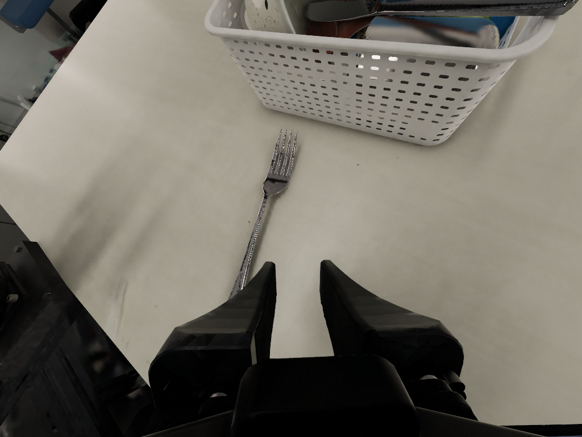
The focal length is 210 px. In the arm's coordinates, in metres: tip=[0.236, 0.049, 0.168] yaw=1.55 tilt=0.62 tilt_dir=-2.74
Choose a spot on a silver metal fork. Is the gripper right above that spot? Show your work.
Silver metal fork: pixel (275, 185)
Spot straight below the gripper: (317, 275)
Error right in the picture ≈ -0.037 m
Error up in the picture ≈ 0.088 m
Picture right, in the arm's axes = (cos(yaw), sin(yaw)) = (cos(1.55), sin(1.55)) = (0.021, 1.000)
Picture up, in the arm's axes = (-sin(yaw), cos(yaw)) = (-1.000, 0.021)
Move = error right * picture right + error up * picture up = -0.037 * (0.021, 1.000) + 0.088 * (-1.000, 0.021) = (-0.089, -0.035) m
New position = tip + move = (0.236, 0.049) + (-0.089, -0.035) = (0.147, 0.014) m
Distance to move = sqrt((-0.089)^2 + (-0.035)^2) = 0.096 m
Lined up (within 0.02 m)? 0.096 >= 0.02, so no
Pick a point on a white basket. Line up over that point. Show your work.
White basket: pixel (331, 101)
Spot straight below the gripper: (317, 275)
Error right in the picture ≈ 0.027 m
Error up in the picture ≈ 0.145 m
Picture right, in the arm's axes = (cos(yaw), sin(yaw)) = (cos(1.55), sin(1.55)) = (0.021, 1.000)
Picture up, in the arm's axes = (-sin(yaw), cos(yaw)) = (-1.000, 0.021)
Move = error right * picture right + error up * picture up = 0.027 * (0.021, 1.000) + 0.145 * (-1.000, 0.021) = (-0.144, 0.030) m
New position = tip + move = (0.236, 0.049) + (-0.144, 0.030) = (0.092, 0.079) m
Distance to move = sqrt((-0.144)^2 + 0.030^2) = 0.147 m
Already lined up (within 0.02 m)? 0.147 >= 0.02, so no
